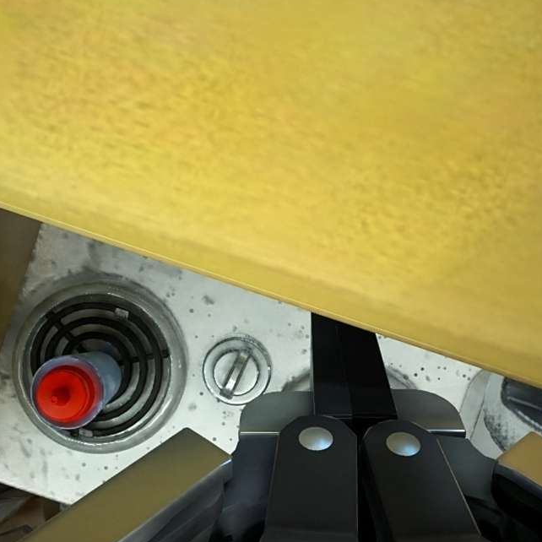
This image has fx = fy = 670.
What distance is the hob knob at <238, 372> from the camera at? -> 50.0 cm
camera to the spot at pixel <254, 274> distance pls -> 10.0 cm
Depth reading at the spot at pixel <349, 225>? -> 10.0 cm
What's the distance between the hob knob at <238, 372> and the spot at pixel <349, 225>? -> 41.0 cm
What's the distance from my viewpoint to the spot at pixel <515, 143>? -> 9.9 cm
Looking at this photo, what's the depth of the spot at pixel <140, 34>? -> 10.0 cm
